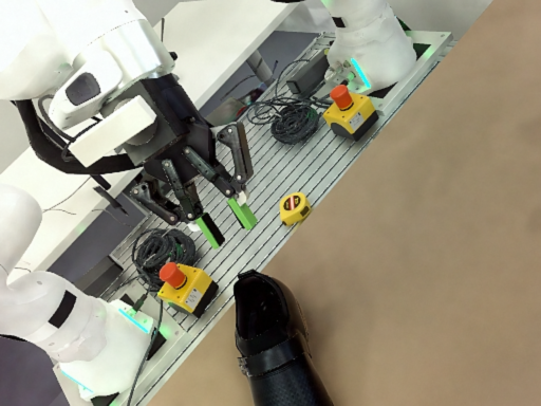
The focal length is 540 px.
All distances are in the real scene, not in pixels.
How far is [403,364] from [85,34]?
0.465 metres

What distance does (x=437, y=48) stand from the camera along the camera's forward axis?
1135 millimetres

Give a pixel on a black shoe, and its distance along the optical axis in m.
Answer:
(258, 323), 0.681 m

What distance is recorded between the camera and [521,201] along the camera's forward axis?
64.0cm

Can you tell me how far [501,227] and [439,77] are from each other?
1.104 feet

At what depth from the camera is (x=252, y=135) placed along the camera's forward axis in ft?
4.354

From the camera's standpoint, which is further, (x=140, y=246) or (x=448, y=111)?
(x=140, y=246)

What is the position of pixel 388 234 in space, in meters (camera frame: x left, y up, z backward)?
(-0.157, -0.042, -0.715)

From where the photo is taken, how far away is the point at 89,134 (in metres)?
0.438

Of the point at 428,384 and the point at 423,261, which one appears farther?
the point at 423,261

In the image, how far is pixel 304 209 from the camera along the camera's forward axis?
1019 mm

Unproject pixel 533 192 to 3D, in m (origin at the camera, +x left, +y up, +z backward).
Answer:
(-0.313, 0.012, -0.639)

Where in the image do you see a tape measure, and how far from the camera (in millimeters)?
[291, 207], 1030 millimeters

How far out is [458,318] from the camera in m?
0.585

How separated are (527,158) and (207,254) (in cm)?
65.0

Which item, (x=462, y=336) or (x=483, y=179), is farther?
(x=483, y=179)

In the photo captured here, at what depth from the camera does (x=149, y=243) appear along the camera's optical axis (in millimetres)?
1168

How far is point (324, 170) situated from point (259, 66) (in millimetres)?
854

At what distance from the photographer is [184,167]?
539mm

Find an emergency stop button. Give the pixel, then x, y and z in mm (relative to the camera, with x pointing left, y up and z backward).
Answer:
[175,292], at (174, -164, -987)
